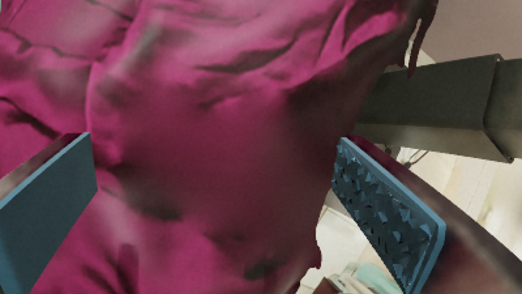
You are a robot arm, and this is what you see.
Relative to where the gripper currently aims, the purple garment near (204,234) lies one centimetre left and nine centimetres down.
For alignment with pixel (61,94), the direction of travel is left.
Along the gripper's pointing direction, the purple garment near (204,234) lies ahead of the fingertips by nine centimetres.
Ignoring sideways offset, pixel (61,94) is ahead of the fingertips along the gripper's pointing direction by nine centimetres.
